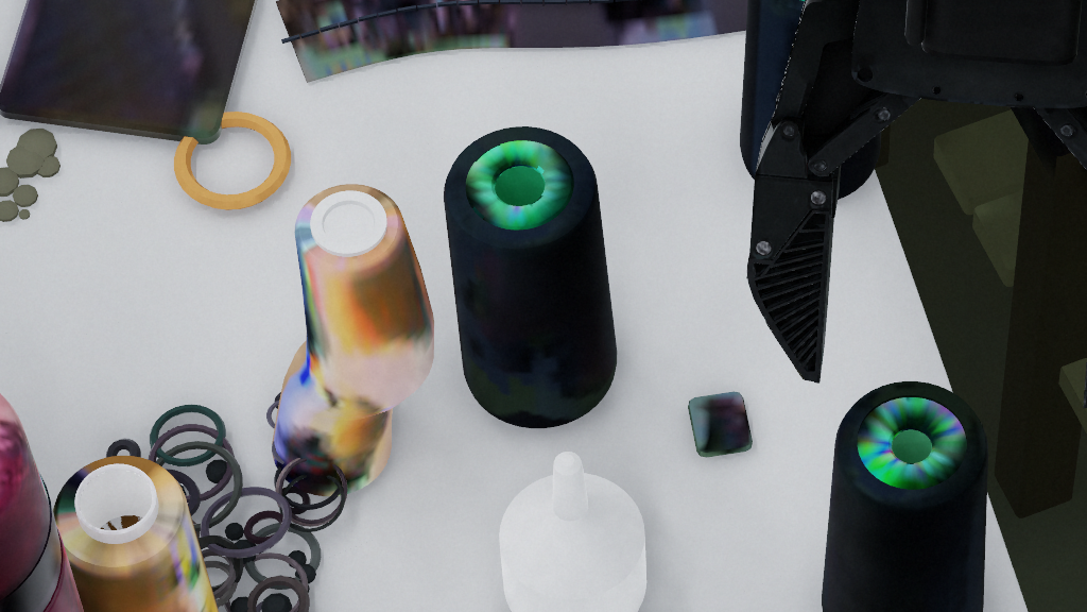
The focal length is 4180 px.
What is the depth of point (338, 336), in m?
1.416
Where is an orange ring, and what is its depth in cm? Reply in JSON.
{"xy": [182, 150], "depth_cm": 155.3}
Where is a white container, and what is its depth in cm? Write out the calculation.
Pixel: (570, 546)
Endpoints: (500, 531), (644, 531)
Apparent span = 644 - 500 = 144 px
Real span ~ 4.9 cm
Distance = focal length * real span / apparent span = 4180 * 4.9 / 144 = 142.2 cm
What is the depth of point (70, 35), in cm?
158.1
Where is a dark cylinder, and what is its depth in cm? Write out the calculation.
Pixel: (882, 514)
Endpoints: (830, 495), (987, 500)
Apparent span = sqrt((987 - 830)**2 + (500 - 495)**2) = 157 px
Real span ~ 5.1 cm
Distance = focal length * real span / apparent span = 4180 * 5.1 / 157 = 135.8 cm
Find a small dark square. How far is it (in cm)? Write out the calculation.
Pixel: (720, 435)
Endpoints: (692, 430), (748, 418)
Apparent span = sqrt((748 - 692)**2 + (430 - 418)**2) = 57 px
Real span ~ 2.0 cm
Distance = focal length * real span / apparent span = 4180 * 2.0 / 57 = 146.7 cm
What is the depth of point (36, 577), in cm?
125.5
